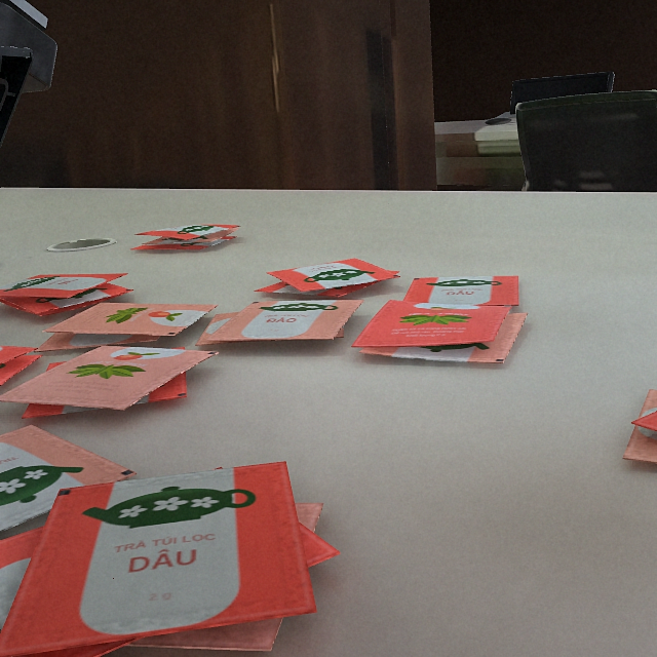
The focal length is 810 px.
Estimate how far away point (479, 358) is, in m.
0.355
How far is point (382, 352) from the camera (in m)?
0.370
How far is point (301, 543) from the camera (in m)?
0.194
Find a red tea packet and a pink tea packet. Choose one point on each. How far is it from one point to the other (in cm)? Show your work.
Red tea packet: at (409, 317), depth ≈ 40.0 cm
Pink tea packet: at (254, 322), depth ≈ 41.7 cm
Gap across the image ≈ 7.8 cm
Depth gap = 41.7 − 40.0 = 1.7 cm
Distance = √(gap across the image² + depth gap²) = √(7.8² + 1.7²) = 8.0 cm
